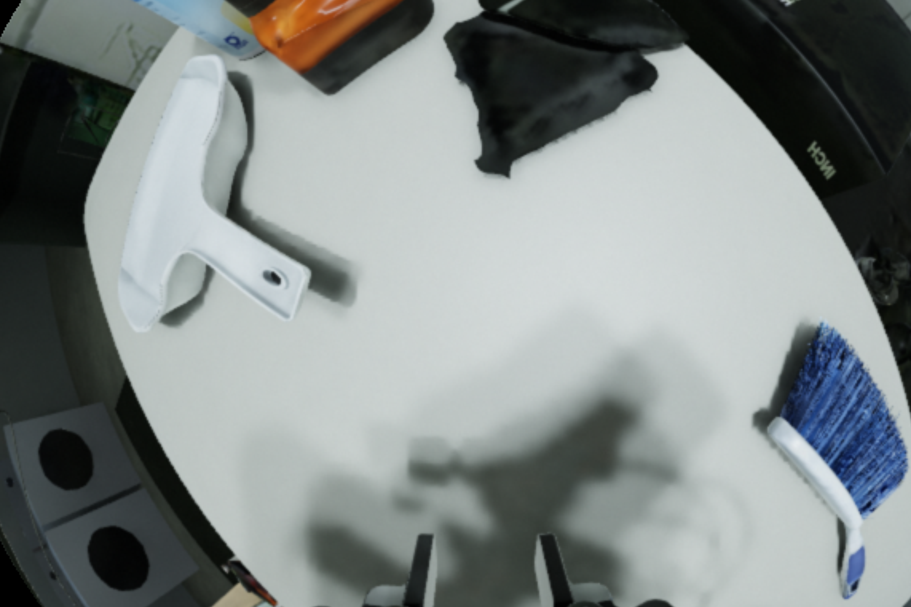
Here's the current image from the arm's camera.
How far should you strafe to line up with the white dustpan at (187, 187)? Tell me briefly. 26.7 centimeters left to line up with the white dustpan.
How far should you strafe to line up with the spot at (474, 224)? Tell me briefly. 0.5 centimeters left to line up with the spot at (474, 224).
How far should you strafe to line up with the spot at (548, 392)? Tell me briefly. 3.7 centimeters right to line up with the spot at (548, 392).
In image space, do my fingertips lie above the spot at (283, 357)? No.
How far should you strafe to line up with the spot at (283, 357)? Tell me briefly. 14.3 centimeters left to line up with the spot at (283, 357).
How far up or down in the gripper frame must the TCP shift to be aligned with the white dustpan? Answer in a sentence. That's 18.2 centimeters up, gripper frame.
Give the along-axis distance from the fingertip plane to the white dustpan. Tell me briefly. 15.1 centimeters in the pointing direction.
